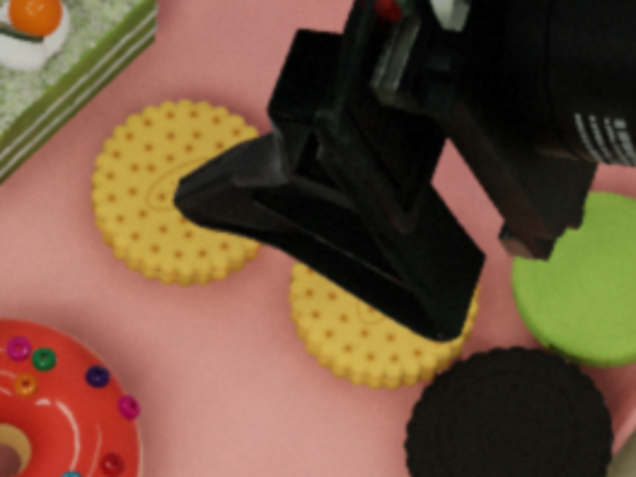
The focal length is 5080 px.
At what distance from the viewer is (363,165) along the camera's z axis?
3.566 feet

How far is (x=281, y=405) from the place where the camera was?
1259 mm

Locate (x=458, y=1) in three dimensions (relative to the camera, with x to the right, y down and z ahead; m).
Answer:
(0.030, -0.050, 1.077)

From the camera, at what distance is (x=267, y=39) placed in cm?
129.5

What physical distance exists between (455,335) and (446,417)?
0.337ft

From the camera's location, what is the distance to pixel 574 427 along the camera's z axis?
1244 mm

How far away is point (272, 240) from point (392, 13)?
0.117m

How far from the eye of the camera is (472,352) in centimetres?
126.8

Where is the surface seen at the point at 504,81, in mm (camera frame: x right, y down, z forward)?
(40, -34, 1103)

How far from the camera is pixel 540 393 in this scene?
1.251 metres

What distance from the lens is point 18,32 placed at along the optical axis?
1.243m

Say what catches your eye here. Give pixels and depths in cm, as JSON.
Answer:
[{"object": "black round cookie", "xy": [506, 470], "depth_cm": 124.1}, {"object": "green cake", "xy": [71, 18], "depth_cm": 126.0}]

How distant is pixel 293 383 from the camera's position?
126.2 centimetres
